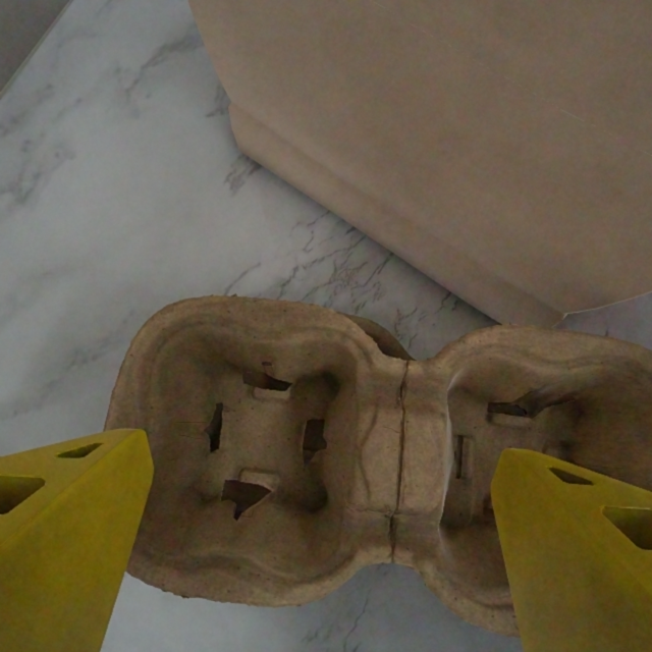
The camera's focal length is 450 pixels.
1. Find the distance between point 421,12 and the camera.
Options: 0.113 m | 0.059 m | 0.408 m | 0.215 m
0.113 m
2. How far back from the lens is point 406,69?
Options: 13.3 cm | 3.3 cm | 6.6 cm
13.3 cm
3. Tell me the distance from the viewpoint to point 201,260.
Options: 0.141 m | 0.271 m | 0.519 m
0.271 m
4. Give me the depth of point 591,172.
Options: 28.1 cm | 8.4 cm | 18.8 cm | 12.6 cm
12.6 cm
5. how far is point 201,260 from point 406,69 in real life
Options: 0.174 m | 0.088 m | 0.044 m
0.174 m
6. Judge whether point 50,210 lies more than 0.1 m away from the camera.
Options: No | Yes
Yes
